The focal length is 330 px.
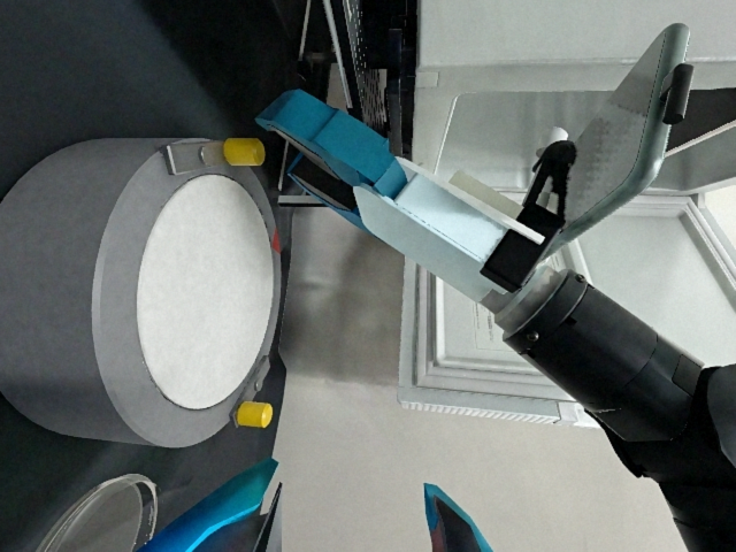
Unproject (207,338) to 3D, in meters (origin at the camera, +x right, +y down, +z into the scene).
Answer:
(-0.112, 0.044, 0.227)

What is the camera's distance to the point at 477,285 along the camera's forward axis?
0.650 feet

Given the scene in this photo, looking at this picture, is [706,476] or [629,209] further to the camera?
[629,209]

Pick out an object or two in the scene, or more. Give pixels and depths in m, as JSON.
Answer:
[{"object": "disc", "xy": [189, 332], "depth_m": 0.207}]

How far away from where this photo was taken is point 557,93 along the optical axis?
0.50m

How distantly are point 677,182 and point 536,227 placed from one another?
49.0 cm

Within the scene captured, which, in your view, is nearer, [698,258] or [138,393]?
[138,393]

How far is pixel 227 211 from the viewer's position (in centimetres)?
24.4

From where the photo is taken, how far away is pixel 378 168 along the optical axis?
0.575 feet

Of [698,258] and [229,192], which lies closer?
[229,192]

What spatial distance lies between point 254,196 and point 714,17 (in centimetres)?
33.6

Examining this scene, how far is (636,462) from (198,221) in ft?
0.97

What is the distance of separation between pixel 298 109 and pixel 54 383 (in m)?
0.19

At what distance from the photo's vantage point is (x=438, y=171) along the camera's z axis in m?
0.51

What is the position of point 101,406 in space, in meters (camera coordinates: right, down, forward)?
(-0.130, 0.064, 0.158)

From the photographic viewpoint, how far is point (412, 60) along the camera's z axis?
234mm

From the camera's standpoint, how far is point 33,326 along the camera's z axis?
14.8 centimetres

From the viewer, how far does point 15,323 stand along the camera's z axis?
5.86 inches
